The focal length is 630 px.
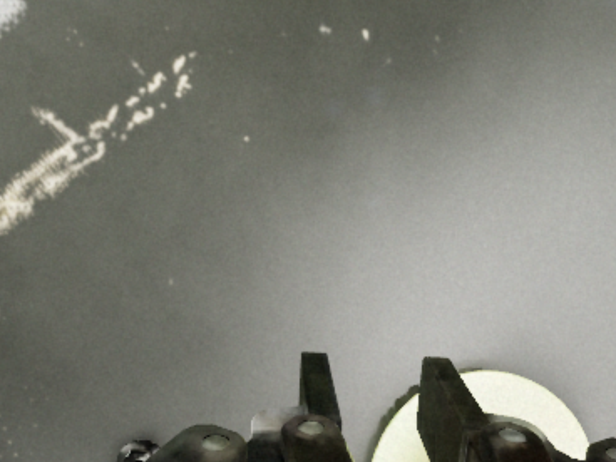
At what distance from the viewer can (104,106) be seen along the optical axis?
0.24m

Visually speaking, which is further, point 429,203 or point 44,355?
point 429,203

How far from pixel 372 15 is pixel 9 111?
0.479 ft

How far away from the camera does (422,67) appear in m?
0.26

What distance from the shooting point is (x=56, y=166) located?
9.25 inches

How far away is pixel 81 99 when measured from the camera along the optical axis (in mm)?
237

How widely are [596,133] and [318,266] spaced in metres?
0.13

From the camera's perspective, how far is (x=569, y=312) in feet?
0.88

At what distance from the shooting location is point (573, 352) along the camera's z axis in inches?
10.58

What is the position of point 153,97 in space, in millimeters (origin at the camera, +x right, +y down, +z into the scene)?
(-60, -51, 242)

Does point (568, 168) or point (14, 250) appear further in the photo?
point (568, 168)

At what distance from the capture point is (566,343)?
10.57 inches

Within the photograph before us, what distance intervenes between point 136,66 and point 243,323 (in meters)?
0.11

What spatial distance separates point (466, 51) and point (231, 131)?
102 mm

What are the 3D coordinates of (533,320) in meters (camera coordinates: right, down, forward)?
(0.093, 0.038, 0.266)

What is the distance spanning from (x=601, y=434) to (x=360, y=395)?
0.348 feet

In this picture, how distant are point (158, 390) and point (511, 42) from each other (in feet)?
0.66

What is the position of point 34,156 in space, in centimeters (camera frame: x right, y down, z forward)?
(-10.4, -2.8, 23.4)

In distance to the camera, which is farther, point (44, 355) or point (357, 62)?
point (357, 62)

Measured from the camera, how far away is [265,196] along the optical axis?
0.25 m

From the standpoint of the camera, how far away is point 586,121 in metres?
0.27
